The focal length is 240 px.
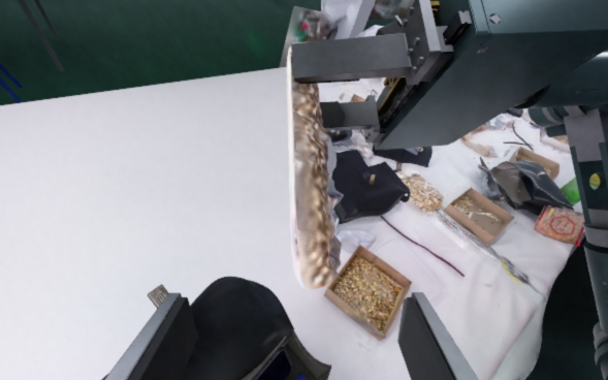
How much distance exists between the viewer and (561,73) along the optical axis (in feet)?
0.47

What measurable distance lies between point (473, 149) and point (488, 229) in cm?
47.6

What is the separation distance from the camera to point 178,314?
83 mm

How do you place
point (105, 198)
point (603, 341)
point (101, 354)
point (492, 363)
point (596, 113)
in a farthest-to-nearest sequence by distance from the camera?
point (105, 198) > point (492, 363) > point (101, 354) > point (603, 341) > point (596, 113)

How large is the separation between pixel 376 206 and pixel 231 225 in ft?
1.32

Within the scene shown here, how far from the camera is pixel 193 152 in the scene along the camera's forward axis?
84.2 centimetres

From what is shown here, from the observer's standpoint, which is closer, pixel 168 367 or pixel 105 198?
pixel 168 367

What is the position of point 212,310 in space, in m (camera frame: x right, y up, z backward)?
(-0.128, -0.168, -0.340)

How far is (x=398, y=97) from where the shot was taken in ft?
0.60

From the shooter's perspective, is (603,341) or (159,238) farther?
(159,238)

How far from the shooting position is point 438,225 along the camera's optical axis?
2.419 ft

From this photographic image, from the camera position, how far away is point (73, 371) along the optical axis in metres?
0.42

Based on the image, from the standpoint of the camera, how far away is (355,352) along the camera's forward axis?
1.588ft

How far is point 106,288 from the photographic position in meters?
0.52

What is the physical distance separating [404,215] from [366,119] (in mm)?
609

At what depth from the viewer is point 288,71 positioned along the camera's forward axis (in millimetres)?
148

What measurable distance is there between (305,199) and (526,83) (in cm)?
16.2

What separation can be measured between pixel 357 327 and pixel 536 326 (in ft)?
1.57

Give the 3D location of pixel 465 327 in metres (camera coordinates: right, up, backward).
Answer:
(0.366, -0.312, -0.539)

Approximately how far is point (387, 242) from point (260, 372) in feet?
1.46

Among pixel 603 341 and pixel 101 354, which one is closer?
pixel 603 341

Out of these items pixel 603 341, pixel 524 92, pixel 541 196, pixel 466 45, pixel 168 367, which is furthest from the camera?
pixel 541 196

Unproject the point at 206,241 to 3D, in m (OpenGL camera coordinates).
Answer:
(-0.245, -0.129, -0.617)
